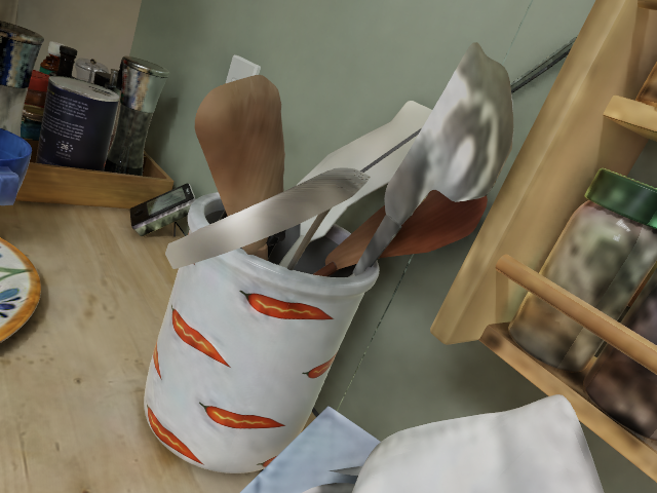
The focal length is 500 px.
### How far into the scene is the spot at pixel <397, 151>, counting from the camera (centimeters)? Number only.
37.5

### How far into the scene is the large dark canister at pixel <78, 136>, counting from the camera (centimeters)? Number only.
64.6

### How far into the scene is the serving utensil at pixel <469, 154>, counting from the camera (centimeters)? Number only.
25.7

### How far into the scene is the silver metal utensil at pixel <256, 227>, counting from the camera (centimeters)? Number only.
14.5

